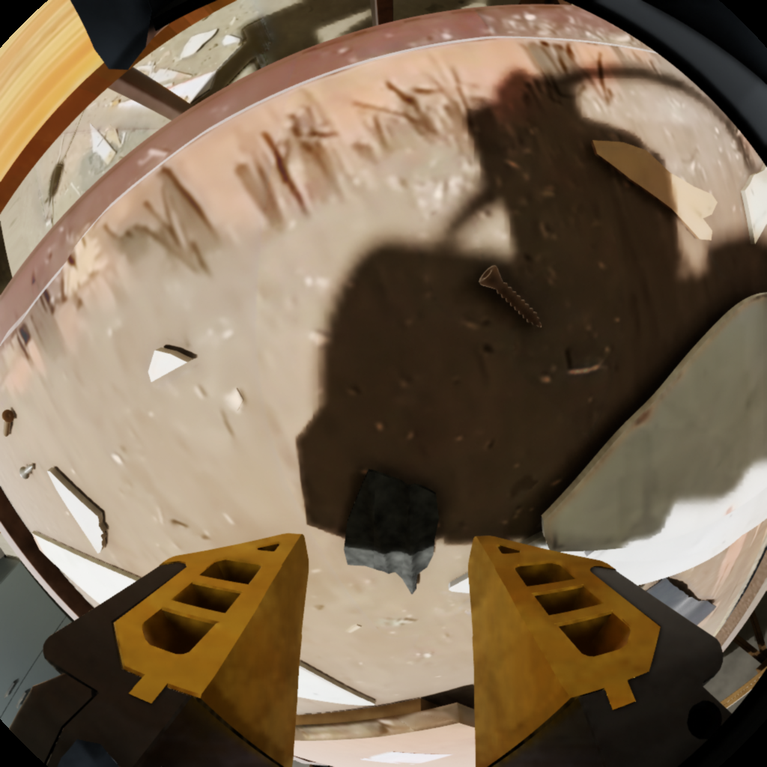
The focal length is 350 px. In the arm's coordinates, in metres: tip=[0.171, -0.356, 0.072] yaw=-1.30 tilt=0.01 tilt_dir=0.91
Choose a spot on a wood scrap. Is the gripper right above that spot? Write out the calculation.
Wood scrap: pixel (652, 177)
Where the gripper would land: (389, 514)
Error right in the picture ≈ 0.074 m
Error up in the picture ≈ 0.104 m
Picture right, in the arm's axes = (cos(yaw), sin(yaw)) = (cos(-1.30), sin(-1.30)) = (0.267, -0.964)
Picture up, in the arm's axes = (-sin(yaw), cos(yaw)) = (0.964, 0.267)
Move = error right × picture right + error up × picture up = 0.074 × (0.267, -0.964) + 0.104 × (0.964, 0.267) = (0.120, -0.044) m
Goal = tip + move = (0.171, -0.356) + (0.120, -0.044) = (0.291, -0.400) m
Length of the move = √(0.120² + (-0.044)²) = 0.128 m
Lined up (within 0.02 m)? 0.128 ≥ 0.02, so no
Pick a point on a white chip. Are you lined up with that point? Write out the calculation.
White chip: pixel (170, 361)
Where the gripper would land: (389, 514)
Error right in the picture ≈ -0.063 m
Error up in the picture ≈ 0.047 m
Picture right, in the arm's axes = (cos(yaw), sin(yaw)) = (cos(-1.30), sin(-1.30)) = (0.267, -0.964)
Picture up, in the arm's axes = (-sin(yaw), cos(yaw)) = (0.964, 0.267)
Move = error right × picture right + error up × picture up = -0.063 × (0.267, -0.964) + 0.047 × (0.964, 0.267) = (0.028, 0.073) m
Goal = tip + move = (0.171, -0.356) + (0.028, 0.073) = (0.199, -0.283) m
Length of the move = √(0.028² + 0.073²) = 0.078 m
Lined up (within 0.02 m)? 0.078 ≥ 0.02, so no
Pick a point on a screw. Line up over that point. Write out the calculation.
Screw: pixel (520, 305)
Where the gripper would land: (389, 514)
Error right in the picture ≈ 0.031 m
Error up in the picture ≈ 0.062 m
Picture right, in the arm's axes = (cos(yaw), sin(yaw)) = (cos(-1.30), sin(-1.30)) = (0.267, -0.964)
Picture up, in the arm's axes = (-sin(yaw), cos(yaw)) = (0.964, 0.267)
Move = error right × picture right + error up × picture up = 0.031 × (0.267, -0.964) + 0.062 × (0.964, 0.267) = (0.068, -0.013) m
Goal = tip + move = (0.171, -0.356) + (0.068, -0.013) = (0.239, -0.369) m
Length of the move = √(0.068² + (-0.013)²) = 0.069 m
Lined up before moving (within 0.02 m)? 0.069 ≥ 0.02, so no
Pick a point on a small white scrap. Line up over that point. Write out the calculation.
Small white scrap: pixel (94, 523)
Where the gripper would land: (389, 514)
Error right in the picture ≈ -0.134 m
Error up in the picture ≈ -0.028 m
Picture right, in the arm's axes = (cos(yaw), sin(yaw)) = (cos(-1.30), sin(-1.30)) = (0.267, -0.964)
Picture up, in the arm's axes = (-sin(yaw), cos(yaw)) = (0.964, 0.267)
Move = error right × picture right + error up × picture up = -0.134 × (0.267, -0.964) + (-0.028) × (0.964, 0.267) = (-0.063, 0.122) m
Goal = tip + move = (0.171, -0.356) + (-0.063, 0.122) = (0.108, -0.234) m
Length of the move = √((-0.063)² + 0.122²) = 0.137 m
Lined up before moving (within 0.02 m)? 0.137 ≥ 0.02, so no
